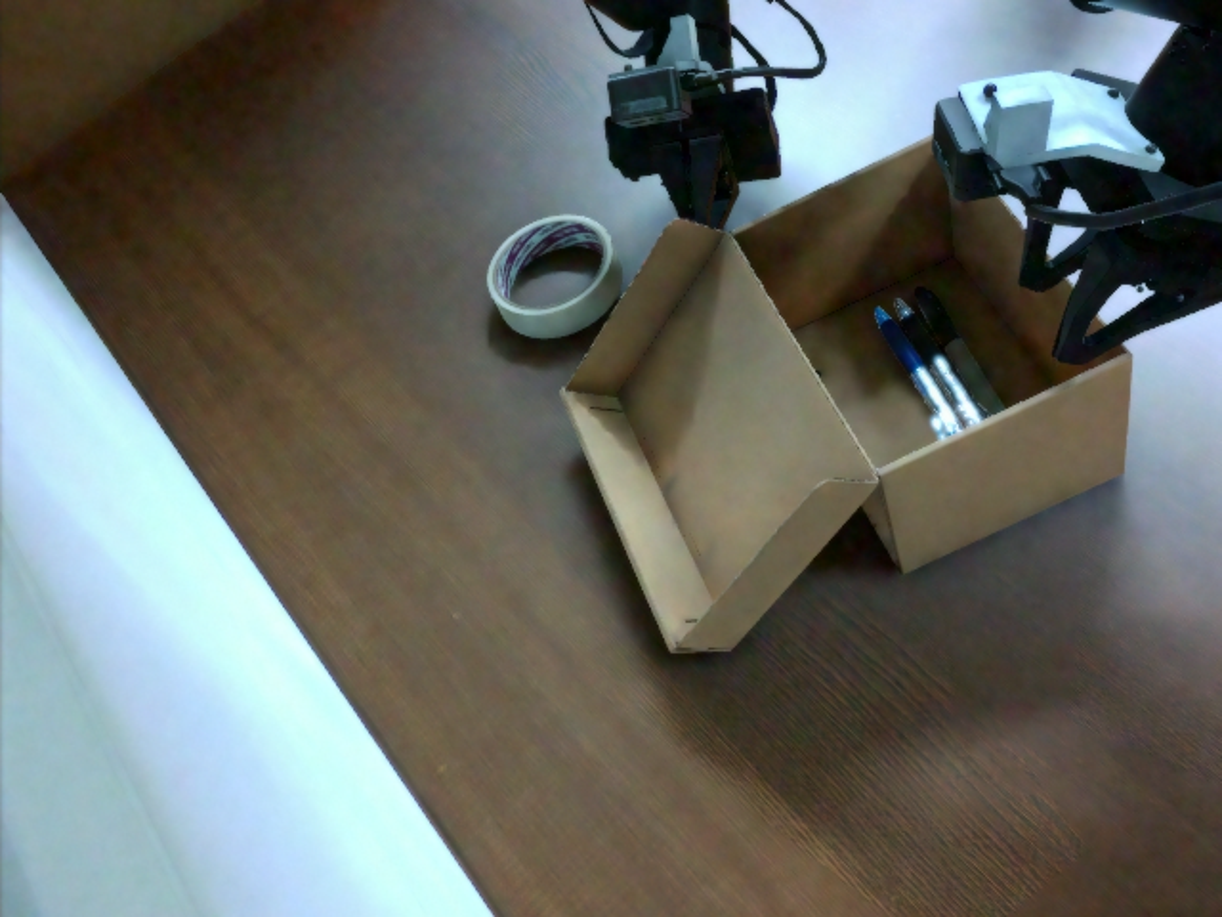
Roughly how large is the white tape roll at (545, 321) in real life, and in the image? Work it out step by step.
Real span ~ 8.7 cm
Opposite edges: (498, 305), (614, 247)
Apparent span = sqrt((614 - 498)**2 + (305 - 247)**2) = 130 px
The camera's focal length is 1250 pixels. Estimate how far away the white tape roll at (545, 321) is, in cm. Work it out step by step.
Depth = focal length * real span / apparent span = 1250 * 8.7 / 130 = 83.7 cm
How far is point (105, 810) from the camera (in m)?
0.294
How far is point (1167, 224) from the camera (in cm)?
48.5
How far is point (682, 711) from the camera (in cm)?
66.5
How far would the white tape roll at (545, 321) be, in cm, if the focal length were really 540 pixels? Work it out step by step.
Depth = focal length * real span / apparent span = 540 * 8.7 / 130 = 36.1 cm
